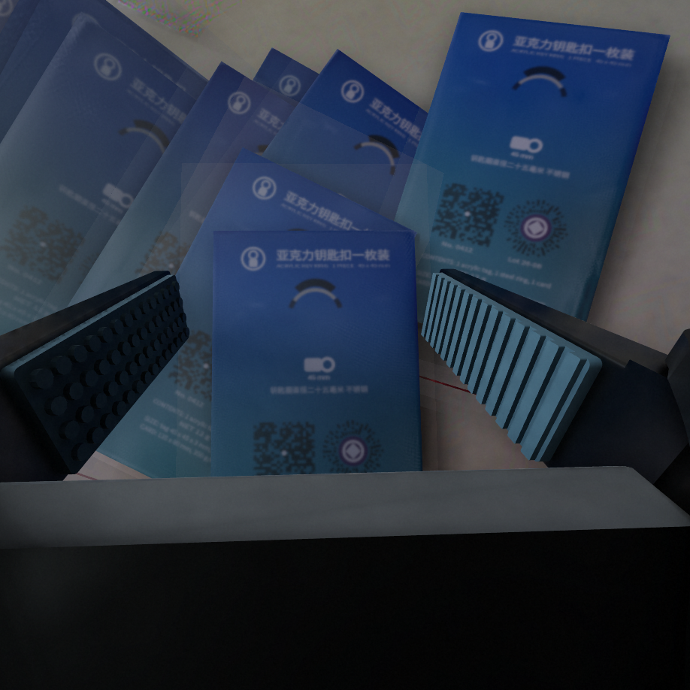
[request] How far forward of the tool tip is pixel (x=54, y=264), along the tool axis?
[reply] ~0.021 meters
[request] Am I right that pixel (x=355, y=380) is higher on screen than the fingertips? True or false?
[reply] false
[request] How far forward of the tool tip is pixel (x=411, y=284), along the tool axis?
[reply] ~0.006 meters
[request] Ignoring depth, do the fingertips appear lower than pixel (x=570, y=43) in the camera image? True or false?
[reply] true
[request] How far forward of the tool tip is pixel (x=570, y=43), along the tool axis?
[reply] ~0.055 meters
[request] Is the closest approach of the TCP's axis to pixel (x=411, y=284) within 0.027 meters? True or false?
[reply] false
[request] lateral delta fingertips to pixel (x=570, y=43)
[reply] 0.108 meters to the right
